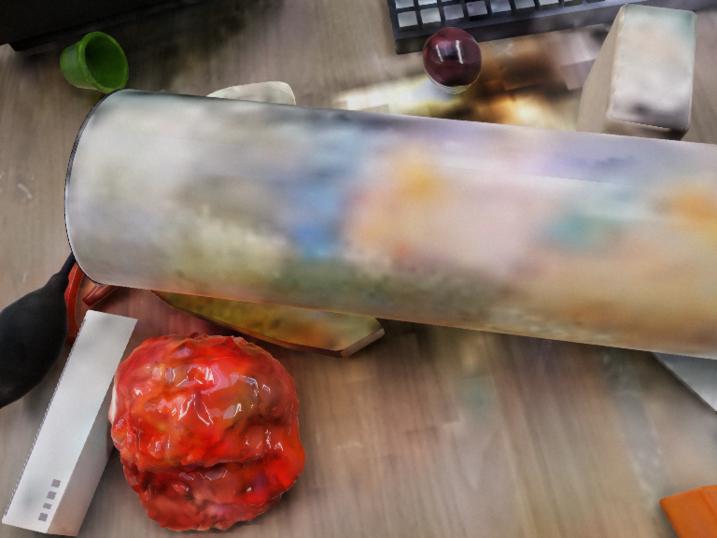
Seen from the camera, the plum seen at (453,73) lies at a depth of 48 cm.
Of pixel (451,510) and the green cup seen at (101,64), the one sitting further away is the green cup seen at (101,64).
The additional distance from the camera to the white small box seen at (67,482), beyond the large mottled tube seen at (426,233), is 7 cm.
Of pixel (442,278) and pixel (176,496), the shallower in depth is pixel (442,278).
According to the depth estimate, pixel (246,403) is 36 cm from the camera.
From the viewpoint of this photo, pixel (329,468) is 40 cm away.
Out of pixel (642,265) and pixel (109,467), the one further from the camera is pixel (109,467).
